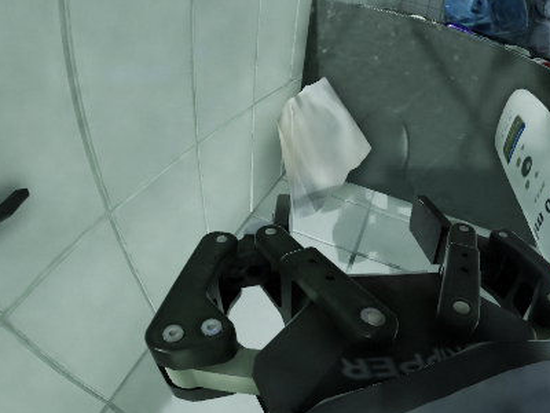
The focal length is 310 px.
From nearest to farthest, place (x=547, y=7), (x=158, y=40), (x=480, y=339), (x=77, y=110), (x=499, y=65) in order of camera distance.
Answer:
(x=480, y=339)
(x=77, y=110)
(x=158, y=40)
(x=499, y=65)
(x=547, y=7)

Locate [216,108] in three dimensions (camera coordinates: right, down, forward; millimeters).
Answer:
(-39, -65, 193)

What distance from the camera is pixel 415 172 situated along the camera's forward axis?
0.321m

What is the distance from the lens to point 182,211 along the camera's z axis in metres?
0.197

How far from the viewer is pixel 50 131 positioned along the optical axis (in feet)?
0.299

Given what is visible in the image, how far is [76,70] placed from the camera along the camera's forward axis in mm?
92

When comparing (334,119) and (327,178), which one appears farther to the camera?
(334,119)

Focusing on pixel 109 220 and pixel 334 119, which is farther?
pixel 334 119

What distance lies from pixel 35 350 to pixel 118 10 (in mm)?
155

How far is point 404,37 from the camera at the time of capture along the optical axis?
0.243 metres

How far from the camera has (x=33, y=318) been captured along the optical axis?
0.101m

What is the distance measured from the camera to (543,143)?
14.6 cm

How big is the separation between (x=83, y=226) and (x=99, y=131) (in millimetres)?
43

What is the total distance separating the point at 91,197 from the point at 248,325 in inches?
5.93

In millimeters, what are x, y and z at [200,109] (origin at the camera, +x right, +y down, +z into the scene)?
(-47, -59, 177)

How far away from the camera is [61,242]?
111 mm
